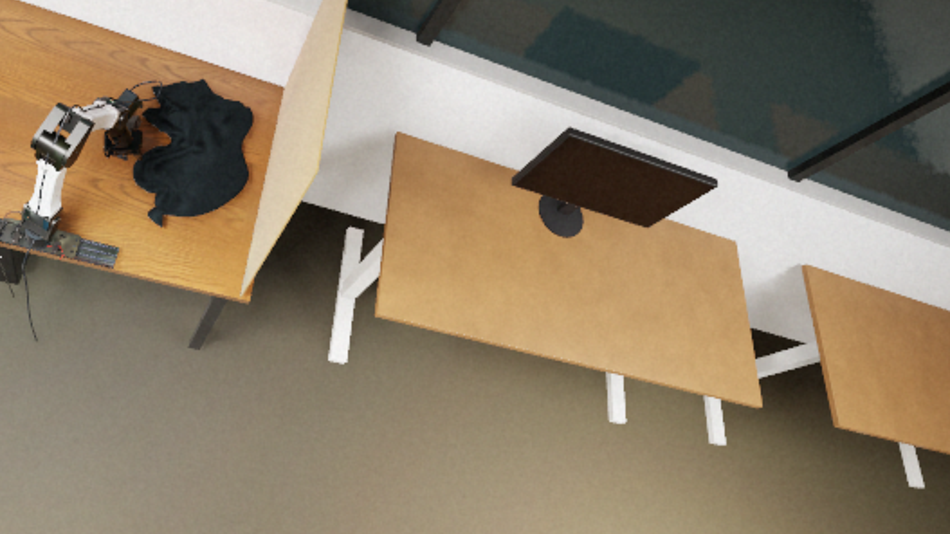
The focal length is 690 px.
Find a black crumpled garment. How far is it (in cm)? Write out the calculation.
Position in the image: (211, 166)
Endpoints: (147, 150), (244, 159)
Size in pixels = √((244 - 147)² + (159 - 150)²) = 97 px
Real size ≈ 29.5 cm
Distance = focal length × real size / size in pixels = 690 × 29.5 / 97 = 209.8 cm
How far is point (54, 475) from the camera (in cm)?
232.7
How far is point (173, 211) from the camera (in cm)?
205.1
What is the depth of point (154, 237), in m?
2.025
